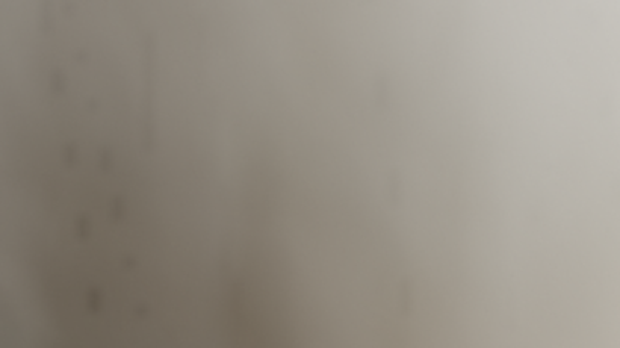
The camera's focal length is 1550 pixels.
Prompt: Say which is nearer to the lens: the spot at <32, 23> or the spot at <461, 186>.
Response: The spot at <32, 23>

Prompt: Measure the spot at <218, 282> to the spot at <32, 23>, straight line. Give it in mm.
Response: 47 millimeters

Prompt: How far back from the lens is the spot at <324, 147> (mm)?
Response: 220 millimeters

